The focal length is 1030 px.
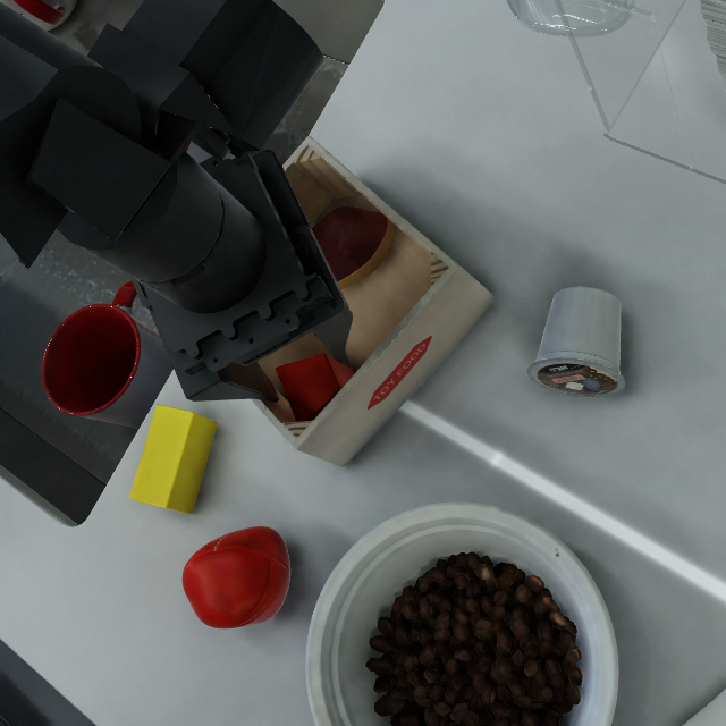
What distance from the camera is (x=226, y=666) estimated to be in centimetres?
60.6

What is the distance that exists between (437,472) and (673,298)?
0.16 metres

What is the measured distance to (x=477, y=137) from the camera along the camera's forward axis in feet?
2.06

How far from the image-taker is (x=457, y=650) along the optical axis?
20.79 inches

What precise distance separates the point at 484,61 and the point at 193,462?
12.02 inches

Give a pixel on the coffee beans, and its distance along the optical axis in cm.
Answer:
[437,607], 53.9 cm

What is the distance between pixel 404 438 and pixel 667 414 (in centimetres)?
14.8

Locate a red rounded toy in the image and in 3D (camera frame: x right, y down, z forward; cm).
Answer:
(254, 572), at (-5.9, 11.4, 56.2)

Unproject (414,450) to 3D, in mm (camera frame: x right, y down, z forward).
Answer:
(30, 50, 593)

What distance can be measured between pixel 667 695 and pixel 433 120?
0.36 meters

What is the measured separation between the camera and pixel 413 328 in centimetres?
55.3

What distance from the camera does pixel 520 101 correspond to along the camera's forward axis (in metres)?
0.62

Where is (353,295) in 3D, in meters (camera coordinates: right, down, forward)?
(-0.006, -0.041, 0.630)

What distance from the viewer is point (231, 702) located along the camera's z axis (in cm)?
59.9

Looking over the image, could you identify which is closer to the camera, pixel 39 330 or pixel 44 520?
pixel 44 520

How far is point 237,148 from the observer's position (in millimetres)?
438

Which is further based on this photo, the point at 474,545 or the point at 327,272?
the point at 474,545

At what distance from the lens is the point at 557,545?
48.8 centimetres

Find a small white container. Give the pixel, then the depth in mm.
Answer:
(565, 354), 523 mm

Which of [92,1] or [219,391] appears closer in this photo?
[219,391]
